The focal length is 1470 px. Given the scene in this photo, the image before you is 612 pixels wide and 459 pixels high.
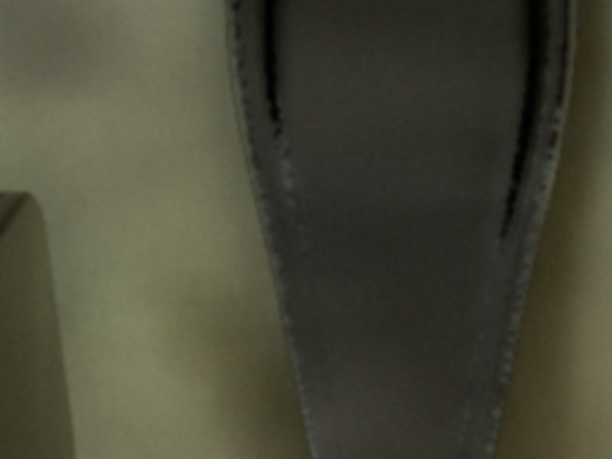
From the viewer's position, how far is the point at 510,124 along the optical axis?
9.4 centimetres

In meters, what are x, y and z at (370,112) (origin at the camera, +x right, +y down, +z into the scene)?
(0.004, -0.007, 0.094)

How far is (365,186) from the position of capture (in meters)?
0.097

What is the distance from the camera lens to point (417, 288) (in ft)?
0.336

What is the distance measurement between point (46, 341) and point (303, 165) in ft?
0.065

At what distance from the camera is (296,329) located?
10.6 centimetres

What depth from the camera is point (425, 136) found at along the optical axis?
9.5cm

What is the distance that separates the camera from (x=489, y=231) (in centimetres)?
9.9

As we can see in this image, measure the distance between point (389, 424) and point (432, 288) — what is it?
12mm

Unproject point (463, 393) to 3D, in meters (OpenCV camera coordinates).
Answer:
(0.011, 0.012, 0.107)

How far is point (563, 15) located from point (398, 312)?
0.084 ft

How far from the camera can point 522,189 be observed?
0.320 feet

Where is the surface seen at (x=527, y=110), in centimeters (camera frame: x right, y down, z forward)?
(1.4, -0.8, 9.3)

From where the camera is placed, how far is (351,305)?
10.3 cm

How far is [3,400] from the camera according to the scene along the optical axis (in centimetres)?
8.3
